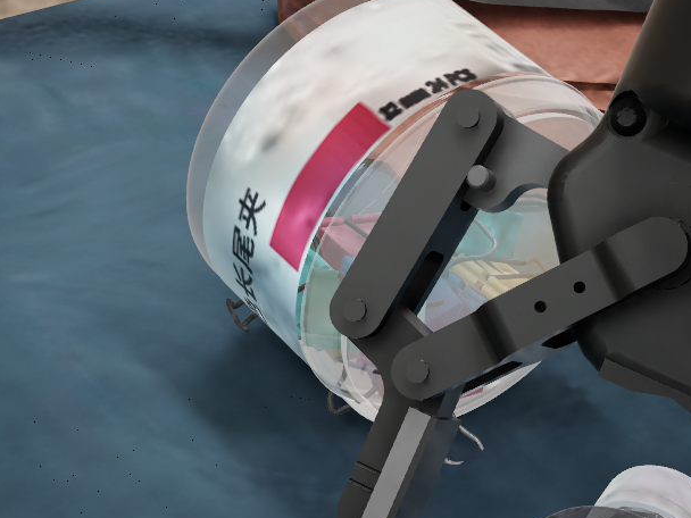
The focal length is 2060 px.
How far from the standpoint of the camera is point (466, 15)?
0.549 metres

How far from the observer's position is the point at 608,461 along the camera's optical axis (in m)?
0.562

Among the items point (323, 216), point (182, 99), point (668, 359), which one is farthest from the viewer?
point (182, 99)

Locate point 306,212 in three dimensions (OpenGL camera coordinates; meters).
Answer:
(-0.010, 0.011, -0.511)

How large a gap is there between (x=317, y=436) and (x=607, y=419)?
3.33 inches

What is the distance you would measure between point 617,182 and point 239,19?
1.046 feet

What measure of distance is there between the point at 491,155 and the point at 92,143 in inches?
9.19

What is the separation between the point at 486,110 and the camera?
435mm

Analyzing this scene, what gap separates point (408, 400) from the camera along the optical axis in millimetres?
439

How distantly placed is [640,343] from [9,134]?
0.924 ft

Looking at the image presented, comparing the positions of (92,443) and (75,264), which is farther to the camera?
(75,264)

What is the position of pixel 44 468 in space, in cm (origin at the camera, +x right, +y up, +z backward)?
(-7.6, -5.3, -52.4)

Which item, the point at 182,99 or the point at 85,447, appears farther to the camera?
the point at 182,99

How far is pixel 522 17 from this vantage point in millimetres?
713

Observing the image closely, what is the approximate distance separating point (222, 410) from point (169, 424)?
1.6 centimetres

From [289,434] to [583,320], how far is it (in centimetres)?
14.5

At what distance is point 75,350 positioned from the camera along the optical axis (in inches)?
22.20

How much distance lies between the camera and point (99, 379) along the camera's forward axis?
55.5 cm

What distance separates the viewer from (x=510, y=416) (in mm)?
571

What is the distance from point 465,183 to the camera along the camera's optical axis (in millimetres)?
437

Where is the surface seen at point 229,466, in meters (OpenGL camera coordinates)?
(-0.030, -0.054, -0.536)

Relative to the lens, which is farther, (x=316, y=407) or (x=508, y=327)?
(x=316, y=407)

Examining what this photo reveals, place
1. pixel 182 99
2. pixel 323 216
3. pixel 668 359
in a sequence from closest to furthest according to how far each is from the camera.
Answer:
1. pixel 668 359
2. pixel 323 216
3. pixel 182 99
